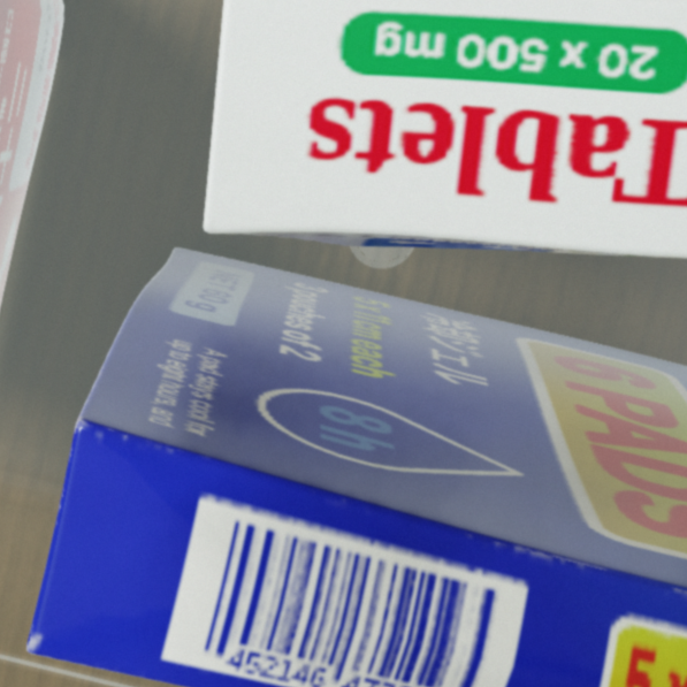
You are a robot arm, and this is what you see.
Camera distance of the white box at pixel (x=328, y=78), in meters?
0.127
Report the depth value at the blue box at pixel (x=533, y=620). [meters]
0.153
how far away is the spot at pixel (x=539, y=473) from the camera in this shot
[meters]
0.180
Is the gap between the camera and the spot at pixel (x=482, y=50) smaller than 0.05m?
No.
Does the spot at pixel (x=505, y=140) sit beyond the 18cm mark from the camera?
No.
